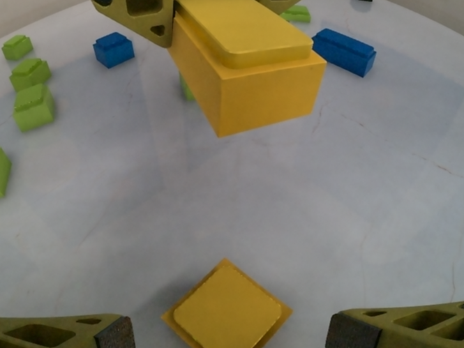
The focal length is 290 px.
Query: Which direction along the image's vertical axis must the gripper shift to point at the long yellow toy brick near 269,76?
Result: Up.
Query: Left/right offset of the small yellow-orange toy brick near 209,310 with respect to the end effector (centimetres)?
Result: Left: 0.6 centimeters.
Query: my fingertips and the small blue toy brick near 104,47, less than 20 centimeters apart? Yes or no?
Result: No.
Query: Which is more near to the fingers, the small green toy brick near 28,113 or the long blue toy brick near 352,61?
Result: The small green toy brick.
Query: How far ahead of your fingertips is the long yellow toy brick near 269,76, counting only the way the gripper faces (centimetres)?
Result: 0.5 centimeters.
